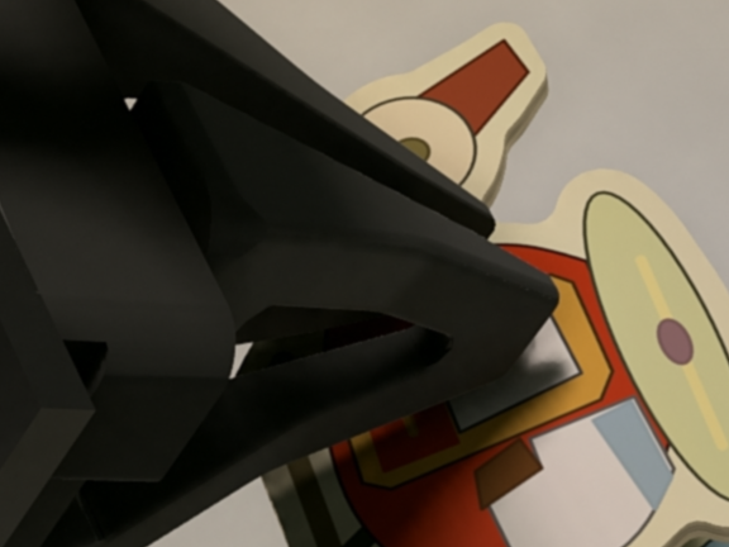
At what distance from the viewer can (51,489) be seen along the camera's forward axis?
15.57 inches

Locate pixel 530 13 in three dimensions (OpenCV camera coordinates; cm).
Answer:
(2.4, -3.7, 56.2)

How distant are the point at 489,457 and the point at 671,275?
0.032 m

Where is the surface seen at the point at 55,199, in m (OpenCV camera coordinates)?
(-0.029, -0.007, 0.371)

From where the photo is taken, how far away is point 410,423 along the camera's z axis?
1.488 feet

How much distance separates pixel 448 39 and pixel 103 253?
0.199m

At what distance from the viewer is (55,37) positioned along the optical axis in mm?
389

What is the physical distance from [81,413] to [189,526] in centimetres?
17.2

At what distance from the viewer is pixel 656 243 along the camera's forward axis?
1.520 ft

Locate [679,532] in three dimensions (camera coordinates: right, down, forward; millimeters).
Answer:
(35, 29, 441)

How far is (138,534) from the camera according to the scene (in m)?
0.422

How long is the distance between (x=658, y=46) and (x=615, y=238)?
9.6 centimetres

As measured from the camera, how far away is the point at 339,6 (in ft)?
1.858

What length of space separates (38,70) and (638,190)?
0.105 meters

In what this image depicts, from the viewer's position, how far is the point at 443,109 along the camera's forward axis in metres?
0.479

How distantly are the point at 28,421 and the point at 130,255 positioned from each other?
2.8 centimetres

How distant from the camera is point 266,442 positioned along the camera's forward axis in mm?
429

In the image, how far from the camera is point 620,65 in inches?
21.84
